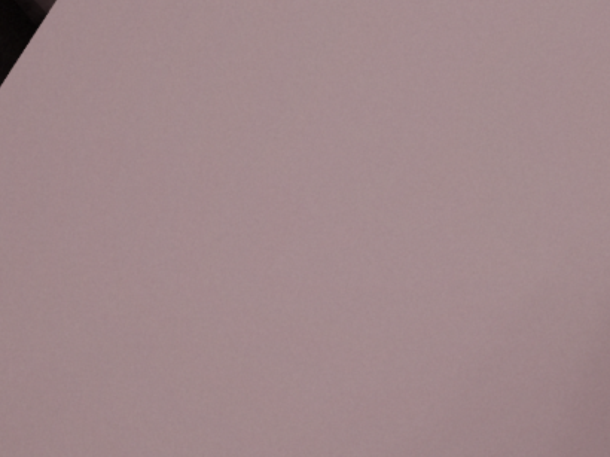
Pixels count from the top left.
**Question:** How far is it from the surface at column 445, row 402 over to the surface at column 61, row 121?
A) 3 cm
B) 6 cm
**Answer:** B

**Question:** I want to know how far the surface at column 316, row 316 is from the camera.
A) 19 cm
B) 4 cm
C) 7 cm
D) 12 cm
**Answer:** C

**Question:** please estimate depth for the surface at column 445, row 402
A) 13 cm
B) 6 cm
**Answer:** B

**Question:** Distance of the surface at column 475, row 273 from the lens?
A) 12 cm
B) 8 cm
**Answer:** B

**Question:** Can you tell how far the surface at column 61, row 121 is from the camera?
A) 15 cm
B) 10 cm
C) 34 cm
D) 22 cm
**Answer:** B

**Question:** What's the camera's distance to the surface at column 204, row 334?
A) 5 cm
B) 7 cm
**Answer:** B

